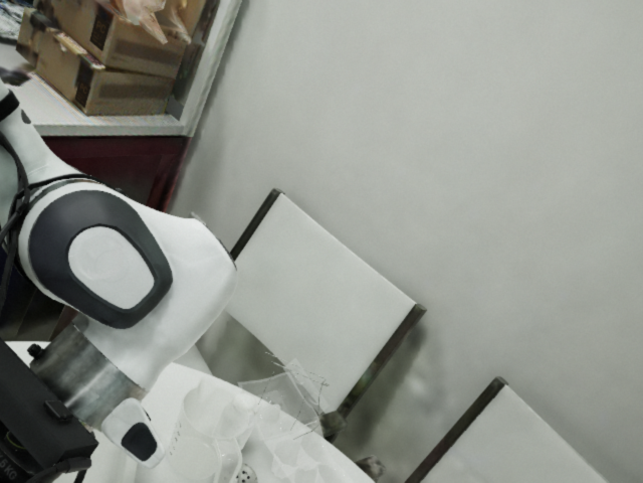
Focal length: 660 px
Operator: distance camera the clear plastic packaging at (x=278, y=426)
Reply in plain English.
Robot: About 89 cm from the camera.
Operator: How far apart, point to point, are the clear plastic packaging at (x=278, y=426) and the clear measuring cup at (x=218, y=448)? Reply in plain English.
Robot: Around 18 cm, point to point.
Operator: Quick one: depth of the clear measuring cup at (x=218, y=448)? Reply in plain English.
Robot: Close to 72 cm.
